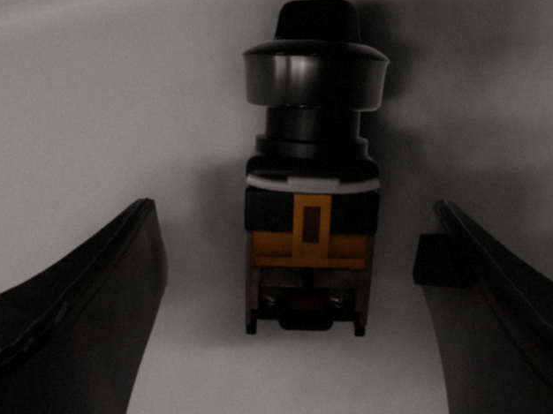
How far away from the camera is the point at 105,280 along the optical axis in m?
0.082

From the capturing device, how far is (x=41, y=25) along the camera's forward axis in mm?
125

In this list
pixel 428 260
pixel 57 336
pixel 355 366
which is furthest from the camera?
pixel 355 366

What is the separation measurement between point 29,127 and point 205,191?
0.055 m

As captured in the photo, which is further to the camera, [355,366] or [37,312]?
[355,366]

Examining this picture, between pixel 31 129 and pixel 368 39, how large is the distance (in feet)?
0.322

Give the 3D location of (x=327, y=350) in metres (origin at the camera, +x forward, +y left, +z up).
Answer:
(0.146, -0.015, -0.043)

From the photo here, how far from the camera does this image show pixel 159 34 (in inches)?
4.94

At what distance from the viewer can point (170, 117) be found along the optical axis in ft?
0.429

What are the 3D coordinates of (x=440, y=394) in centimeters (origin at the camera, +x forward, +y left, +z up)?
(15.0, -5.2, -6.2)

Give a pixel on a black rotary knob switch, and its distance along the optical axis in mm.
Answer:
(310, 128), 103 mm

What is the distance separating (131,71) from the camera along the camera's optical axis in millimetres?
128

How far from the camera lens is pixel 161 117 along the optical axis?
0.429 ft

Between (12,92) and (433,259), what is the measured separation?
0.398ft

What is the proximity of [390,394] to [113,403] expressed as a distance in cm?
9.4

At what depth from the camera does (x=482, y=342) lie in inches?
3.03

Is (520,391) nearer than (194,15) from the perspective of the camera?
Yes

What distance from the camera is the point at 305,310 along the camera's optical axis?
0.109 meters
